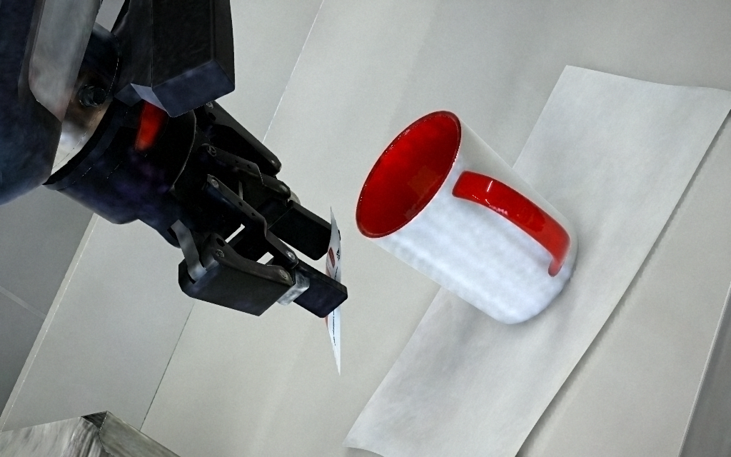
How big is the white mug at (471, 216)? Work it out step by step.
True size ~ 13.6 cm
Endpoints: (380, 155), (567, 280)
Size in pixels = sqrt((567 - 380)**2 + (280 - 155)**2) = 225 px
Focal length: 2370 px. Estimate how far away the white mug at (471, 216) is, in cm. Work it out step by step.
Depth = focal length * true size / size in pixels = 2370 * 13.6 / 225 = 143.3 cm
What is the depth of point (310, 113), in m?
1.826
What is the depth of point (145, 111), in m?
1.180
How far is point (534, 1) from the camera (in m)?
1.650
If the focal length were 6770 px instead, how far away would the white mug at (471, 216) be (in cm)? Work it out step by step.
Depth = focal length * true size / size in pixels = 6770 * 13.6 / 225 = 409.2 cm
